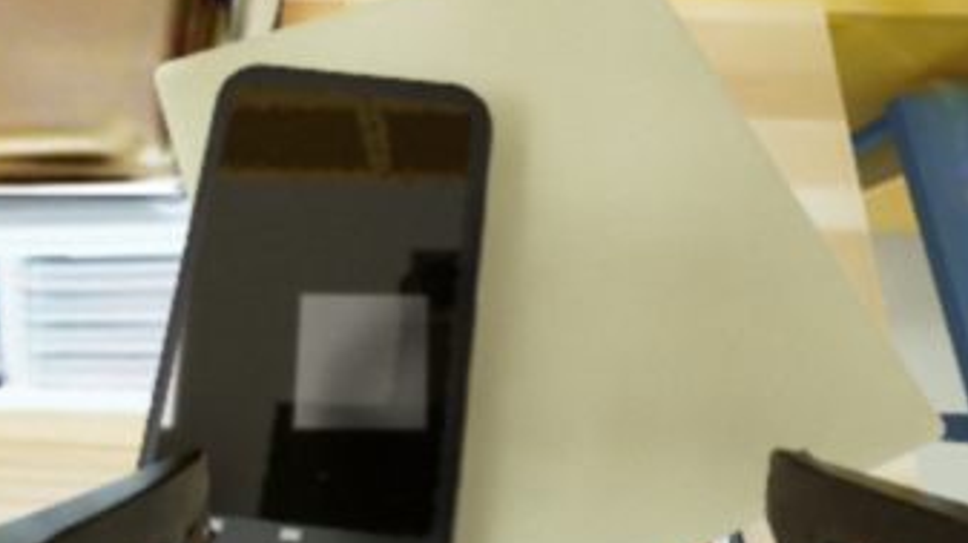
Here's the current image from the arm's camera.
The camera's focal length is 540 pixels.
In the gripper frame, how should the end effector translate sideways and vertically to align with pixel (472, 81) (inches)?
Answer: Right by 0.2 inches, up by 2.8 inches.
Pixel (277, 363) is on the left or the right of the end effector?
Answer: Left.
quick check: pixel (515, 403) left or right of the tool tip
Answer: Right.
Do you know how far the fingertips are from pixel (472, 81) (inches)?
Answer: 4.9 inches.
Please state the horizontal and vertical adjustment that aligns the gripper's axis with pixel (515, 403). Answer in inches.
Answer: Right by 0.6 inches, down by 0.6 inches.
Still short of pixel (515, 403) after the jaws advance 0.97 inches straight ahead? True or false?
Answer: True.
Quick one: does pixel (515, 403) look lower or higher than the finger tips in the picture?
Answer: Higher.
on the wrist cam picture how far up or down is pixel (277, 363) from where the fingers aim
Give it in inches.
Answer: Up by 0.2 inches.
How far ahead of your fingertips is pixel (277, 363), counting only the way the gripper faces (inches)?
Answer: 1.4 inches.
